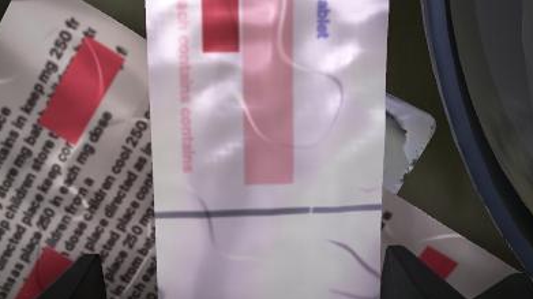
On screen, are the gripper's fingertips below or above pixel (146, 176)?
Below
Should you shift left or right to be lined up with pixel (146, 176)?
Left
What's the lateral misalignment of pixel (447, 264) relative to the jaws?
42 mm right
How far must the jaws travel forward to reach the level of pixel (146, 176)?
Around 11 mm
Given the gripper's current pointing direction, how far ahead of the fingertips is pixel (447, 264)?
Around 6 mm
